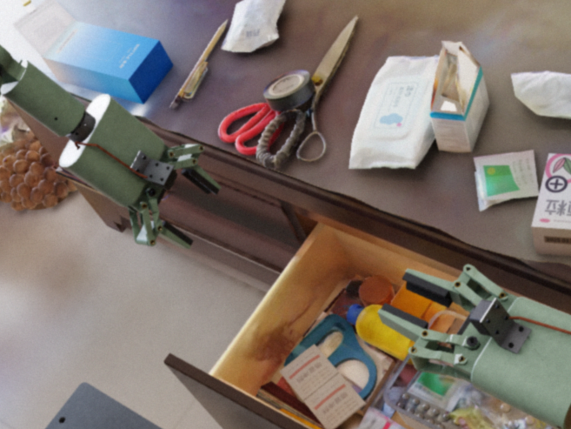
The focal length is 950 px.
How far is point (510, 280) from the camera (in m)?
1.112
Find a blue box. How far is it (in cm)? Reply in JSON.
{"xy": [72, 58], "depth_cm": 136.5}
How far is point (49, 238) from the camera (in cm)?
200.0
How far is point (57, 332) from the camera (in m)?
1.855
